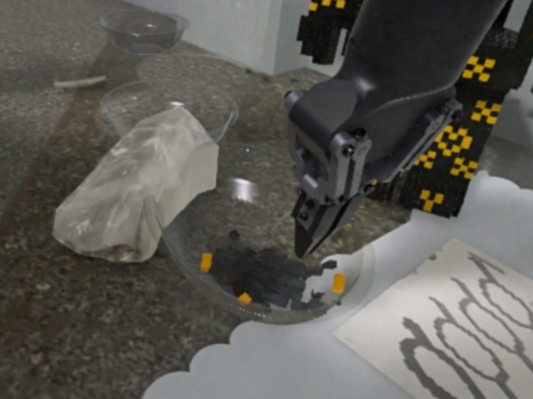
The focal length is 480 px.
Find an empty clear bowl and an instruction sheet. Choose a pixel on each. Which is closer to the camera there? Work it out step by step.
Empty clear bowl: pixel (161, 30), depth ≈ 95.7 cm
Instruction sheet: pixel (469, 323), depth ≈ 37.7 cm
Compare the depths: 37.7 < 95.7
Answer: instruction sheet
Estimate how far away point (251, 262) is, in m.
0.411
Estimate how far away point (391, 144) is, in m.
0.238
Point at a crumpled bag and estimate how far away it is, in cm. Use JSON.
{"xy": [164, 145], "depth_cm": 42.6}
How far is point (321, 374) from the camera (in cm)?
33.6
